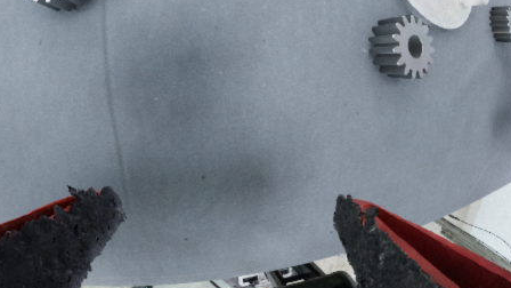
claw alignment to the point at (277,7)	2 centimetres to the right and 9 centimetres up
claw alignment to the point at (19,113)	13 centimetres to the left and 3 centimetres up
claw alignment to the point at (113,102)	7 centimetres to the left and 4 centimetres up
